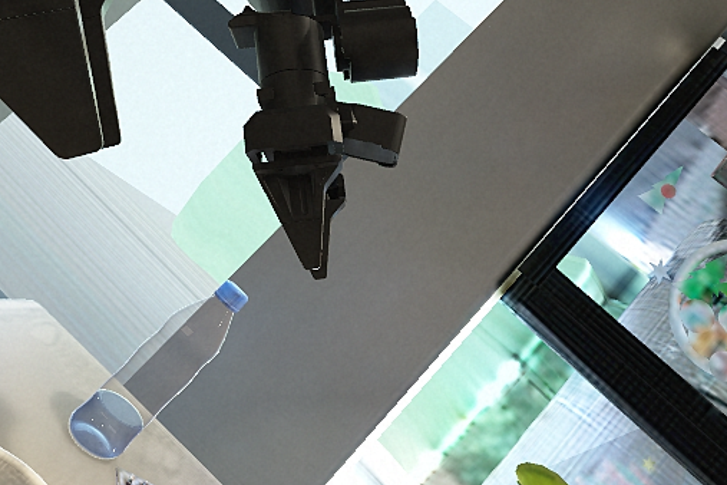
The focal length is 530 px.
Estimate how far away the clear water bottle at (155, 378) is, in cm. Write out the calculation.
Actual span ≈ 6.2 cm
Opposite edges: (132, 355), (174, 397)
Apparent span = √((174 - 132)² + (397 - 355)²) = 59 px
Depth = focal length · actual span / apparent span = 530 · 6.2 / 59 = 55.7 cm
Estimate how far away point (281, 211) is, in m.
0.357
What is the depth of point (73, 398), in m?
0.594
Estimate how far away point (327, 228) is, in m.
0.464
